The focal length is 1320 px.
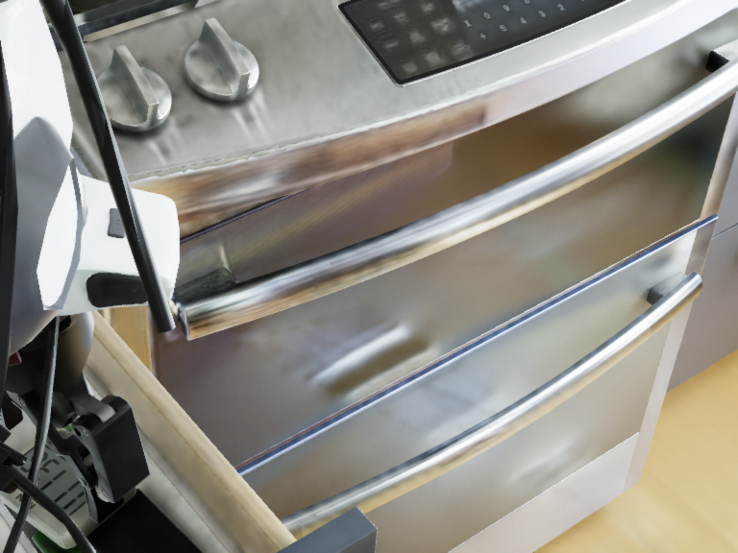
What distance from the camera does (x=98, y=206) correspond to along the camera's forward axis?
0.673 m

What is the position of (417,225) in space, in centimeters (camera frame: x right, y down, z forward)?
(3.8, -4.0, 102.9)

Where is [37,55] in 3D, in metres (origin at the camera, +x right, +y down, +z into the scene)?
(-0.144, -0.096, 0.575)

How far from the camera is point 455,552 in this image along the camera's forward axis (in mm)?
1535

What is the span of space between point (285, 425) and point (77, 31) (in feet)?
2.873

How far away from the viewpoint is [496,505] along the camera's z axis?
1533 mm

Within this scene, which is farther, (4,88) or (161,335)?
(161,335)

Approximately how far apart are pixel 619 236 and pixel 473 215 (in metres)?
0.352

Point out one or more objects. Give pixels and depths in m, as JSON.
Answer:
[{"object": "range knob", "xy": [128, 88], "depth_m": 0.864}]

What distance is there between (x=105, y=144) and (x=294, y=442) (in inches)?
34.76

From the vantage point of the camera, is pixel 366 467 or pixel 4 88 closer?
pixel 4 88

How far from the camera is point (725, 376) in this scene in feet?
6.584

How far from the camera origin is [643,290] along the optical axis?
1.458 meters

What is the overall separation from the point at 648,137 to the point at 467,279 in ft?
0.681

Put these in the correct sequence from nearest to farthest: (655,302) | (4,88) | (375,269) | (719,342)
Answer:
(4,88)
(375,269)
(655,302)
(719,342)

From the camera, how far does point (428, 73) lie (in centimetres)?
96.1

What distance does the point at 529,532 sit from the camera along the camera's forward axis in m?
1.639

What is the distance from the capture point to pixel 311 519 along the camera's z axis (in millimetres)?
1190
